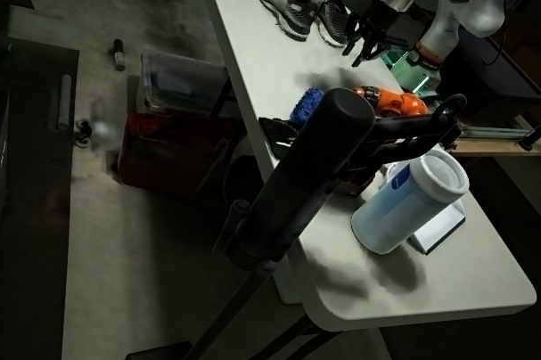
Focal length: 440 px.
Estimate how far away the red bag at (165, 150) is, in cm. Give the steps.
Real span ≈ 37.4 cm
Opposite edges: (123, 140), (216, 163)
Span in the image = √((216 - 123)² + (163 - 140)²) = 96 px
Distance from the camera = focal length × real span / span in the image = 440 × 37.4 / 96 = 171.4 cm
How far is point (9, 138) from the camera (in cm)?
174.6
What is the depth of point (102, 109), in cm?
206.2
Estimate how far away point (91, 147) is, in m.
1.89
